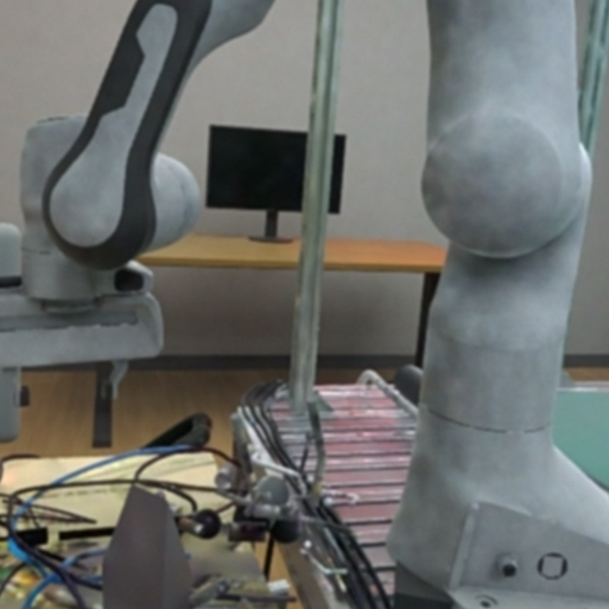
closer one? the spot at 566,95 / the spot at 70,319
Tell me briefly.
The nearer one is the spot at 566,95.
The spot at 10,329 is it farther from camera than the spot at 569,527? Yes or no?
yes
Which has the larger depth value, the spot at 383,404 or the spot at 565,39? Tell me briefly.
The spot at 383,404 is the farther one.
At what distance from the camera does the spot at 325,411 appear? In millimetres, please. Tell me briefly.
The depth is 1049 mm.
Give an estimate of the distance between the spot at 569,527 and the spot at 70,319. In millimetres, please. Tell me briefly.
~498 mm
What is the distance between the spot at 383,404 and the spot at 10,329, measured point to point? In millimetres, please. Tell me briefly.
601 mm or so.
